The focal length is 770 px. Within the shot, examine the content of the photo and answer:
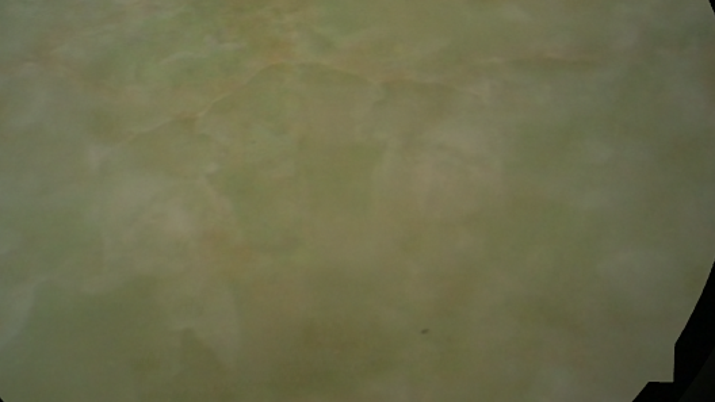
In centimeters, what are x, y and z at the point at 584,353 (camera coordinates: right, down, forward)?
(4.9, 3.3, 16.8)

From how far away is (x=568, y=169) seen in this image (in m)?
0.20

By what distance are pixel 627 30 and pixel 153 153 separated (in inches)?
5.46

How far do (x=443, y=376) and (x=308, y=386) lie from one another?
0.03 m

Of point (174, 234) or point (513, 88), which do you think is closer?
point (174, 234)

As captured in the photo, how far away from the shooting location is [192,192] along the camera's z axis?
0.20 metres

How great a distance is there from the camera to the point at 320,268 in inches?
7.16

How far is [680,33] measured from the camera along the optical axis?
224mm

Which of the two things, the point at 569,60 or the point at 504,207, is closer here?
the point at 504,207

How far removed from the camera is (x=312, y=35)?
228mm

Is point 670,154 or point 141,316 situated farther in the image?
point 670,154

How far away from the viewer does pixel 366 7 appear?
0.23 metres

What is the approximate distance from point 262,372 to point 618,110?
0.12 m

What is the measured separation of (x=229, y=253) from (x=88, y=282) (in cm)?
3.4

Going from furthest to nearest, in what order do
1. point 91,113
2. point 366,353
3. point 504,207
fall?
point 91,113
point 504,207
point 366,353

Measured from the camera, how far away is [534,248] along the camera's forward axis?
0.18 metres

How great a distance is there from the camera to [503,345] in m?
0.17

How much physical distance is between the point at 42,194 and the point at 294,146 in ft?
0.22

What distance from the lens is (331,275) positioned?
0.18 m

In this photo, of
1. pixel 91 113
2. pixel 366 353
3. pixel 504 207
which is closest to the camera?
pixel 366 353

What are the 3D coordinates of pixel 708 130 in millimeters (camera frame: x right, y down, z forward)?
(91, -18, 203)

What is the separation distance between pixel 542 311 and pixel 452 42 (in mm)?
88

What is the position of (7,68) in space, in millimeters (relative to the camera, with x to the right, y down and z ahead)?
(-102, -39, 223)
